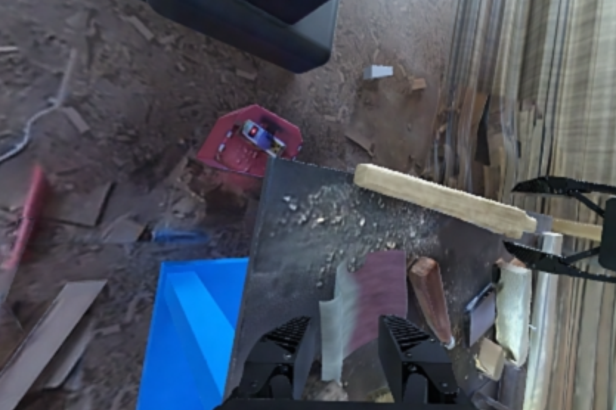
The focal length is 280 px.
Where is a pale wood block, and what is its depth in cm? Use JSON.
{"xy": [513, 301], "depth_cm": 46.2}
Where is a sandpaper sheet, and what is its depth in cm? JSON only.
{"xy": [355, 300], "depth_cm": 26.2}
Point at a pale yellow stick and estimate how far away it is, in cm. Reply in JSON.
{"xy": [426, 190], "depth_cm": 30.1}
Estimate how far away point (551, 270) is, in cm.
32.6
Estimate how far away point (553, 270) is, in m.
0.325
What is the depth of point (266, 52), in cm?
81.6
